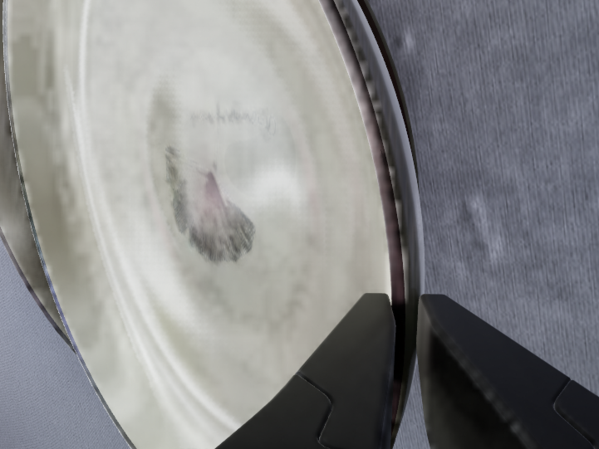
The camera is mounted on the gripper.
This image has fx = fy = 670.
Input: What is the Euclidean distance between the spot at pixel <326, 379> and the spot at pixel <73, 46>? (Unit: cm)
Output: 17.4 centimeters
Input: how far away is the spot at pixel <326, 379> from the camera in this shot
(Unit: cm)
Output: 7.5 centimeters
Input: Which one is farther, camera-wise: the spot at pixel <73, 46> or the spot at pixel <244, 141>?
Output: the spot at pixel <73, 46>
